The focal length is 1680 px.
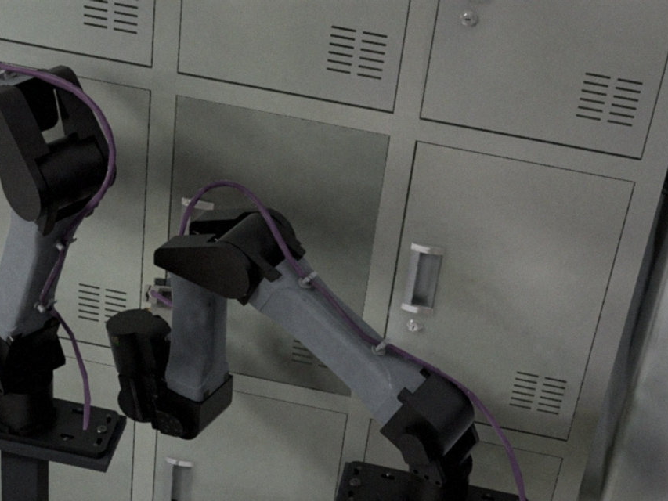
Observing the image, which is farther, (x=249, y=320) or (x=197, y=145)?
(x=249, y=320)

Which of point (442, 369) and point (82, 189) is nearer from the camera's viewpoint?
point (82, 189)

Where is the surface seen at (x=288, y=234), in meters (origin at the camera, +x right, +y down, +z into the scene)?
(-0.048, -0.017, 1.778)

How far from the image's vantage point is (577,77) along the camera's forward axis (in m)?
1.915

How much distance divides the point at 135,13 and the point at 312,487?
76.0cm

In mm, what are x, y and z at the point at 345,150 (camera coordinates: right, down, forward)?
(14, -121, 2030)

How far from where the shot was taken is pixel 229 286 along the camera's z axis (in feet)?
5.754

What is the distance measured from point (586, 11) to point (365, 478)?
1.869ft

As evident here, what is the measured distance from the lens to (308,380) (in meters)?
2.257

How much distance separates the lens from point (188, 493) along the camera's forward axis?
242.8 cm

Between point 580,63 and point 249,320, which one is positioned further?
point 249,320

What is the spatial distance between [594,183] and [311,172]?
1.126 ft

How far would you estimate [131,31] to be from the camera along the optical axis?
2.075 metres

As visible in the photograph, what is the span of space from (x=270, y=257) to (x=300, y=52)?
0.312 metres

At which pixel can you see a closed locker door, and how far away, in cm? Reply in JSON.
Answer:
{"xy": [252, 39], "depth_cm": 196.2}

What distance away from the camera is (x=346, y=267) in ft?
7.000

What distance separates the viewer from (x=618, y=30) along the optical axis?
187.1 cm

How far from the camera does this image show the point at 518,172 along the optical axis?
2004mm
